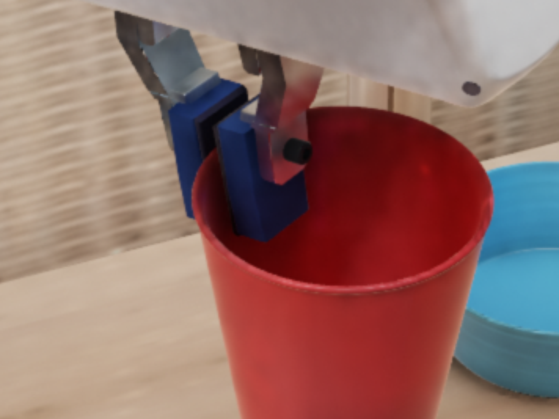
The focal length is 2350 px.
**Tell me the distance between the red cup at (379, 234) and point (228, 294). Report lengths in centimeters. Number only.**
6.7

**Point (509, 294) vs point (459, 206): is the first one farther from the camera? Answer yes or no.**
Yes

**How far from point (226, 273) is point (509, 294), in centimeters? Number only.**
44.0

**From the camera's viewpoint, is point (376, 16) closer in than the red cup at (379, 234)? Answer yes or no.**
Yes

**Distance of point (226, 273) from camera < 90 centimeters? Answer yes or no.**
Yes

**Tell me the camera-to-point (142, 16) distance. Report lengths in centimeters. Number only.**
59.9

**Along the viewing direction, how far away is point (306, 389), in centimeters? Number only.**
60.7

